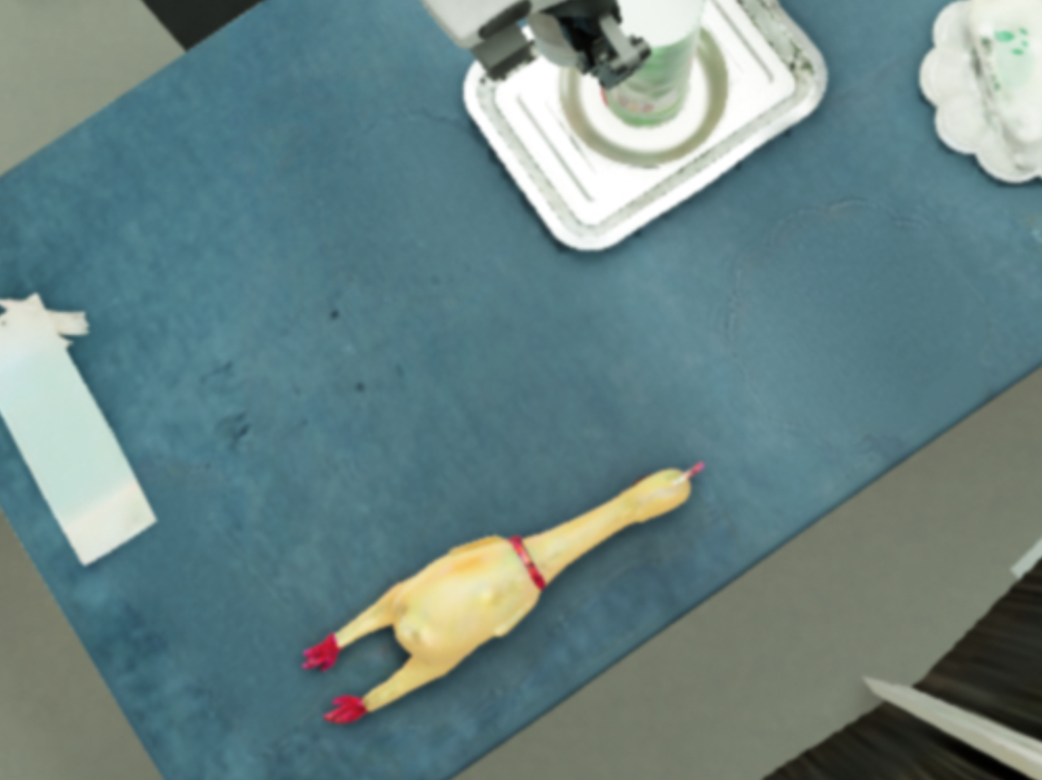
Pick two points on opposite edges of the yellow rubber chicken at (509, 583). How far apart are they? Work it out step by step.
Physical span ≈ 6.2 cm
Endpoints: (480, 540), (528, 611)
Span in the image = sqrt((528 - 480)^2 + (611 - 540)^2) = 86 px
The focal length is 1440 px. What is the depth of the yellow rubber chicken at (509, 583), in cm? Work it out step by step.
Distance = focal length * physical span / span in the image = 1440 * 6.2 / 86 = 103.8 cm
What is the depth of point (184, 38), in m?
1.500
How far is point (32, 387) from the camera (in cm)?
114.5
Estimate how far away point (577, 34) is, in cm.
84.2
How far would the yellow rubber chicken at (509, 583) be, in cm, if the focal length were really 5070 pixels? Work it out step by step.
Distance = focal length * physical span / span in the image = 5070 * 6.2 / 86 = 365.5 cm
